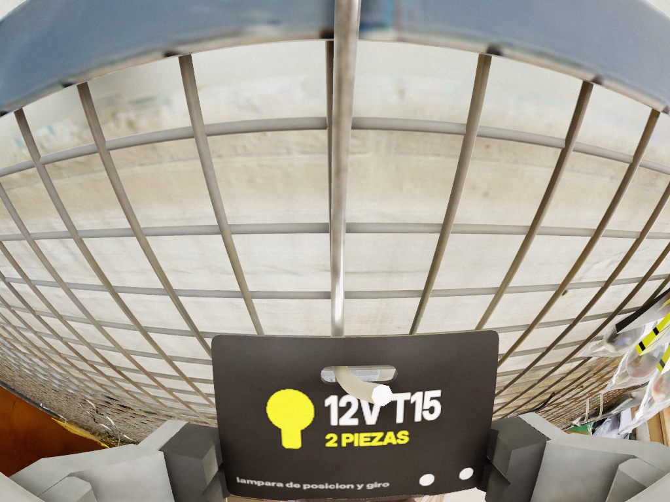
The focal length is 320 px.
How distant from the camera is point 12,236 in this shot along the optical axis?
70 mm

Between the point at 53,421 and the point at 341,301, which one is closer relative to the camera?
the point at 341,301

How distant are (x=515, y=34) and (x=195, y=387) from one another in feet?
0.59

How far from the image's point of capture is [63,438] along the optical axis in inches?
28.59

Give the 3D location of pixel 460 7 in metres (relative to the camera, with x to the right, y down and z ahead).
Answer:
(0.017, -0.034, 0.033)

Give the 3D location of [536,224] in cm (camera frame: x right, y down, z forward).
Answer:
(4.8, -0.6, 6.6)

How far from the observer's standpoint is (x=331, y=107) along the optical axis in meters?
0.05

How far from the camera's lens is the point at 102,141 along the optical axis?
51mm

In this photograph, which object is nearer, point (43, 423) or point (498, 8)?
point (498, 8)

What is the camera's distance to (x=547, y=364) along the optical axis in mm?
141

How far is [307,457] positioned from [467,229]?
0.200 feet

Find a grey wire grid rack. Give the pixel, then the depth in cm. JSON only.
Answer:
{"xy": [85, 48], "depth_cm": 3.3}

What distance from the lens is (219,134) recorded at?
0.05 metres

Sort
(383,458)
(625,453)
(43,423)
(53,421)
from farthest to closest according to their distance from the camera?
1. (53,421)
2. (43,423)
3. (383,458)
4. (625,453)

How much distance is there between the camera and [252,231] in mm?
70

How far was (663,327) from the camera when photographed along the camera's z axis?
74 millimetres

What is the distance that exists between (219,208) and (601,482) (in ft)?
0.31

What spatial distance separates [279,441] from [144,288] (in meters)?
0.06
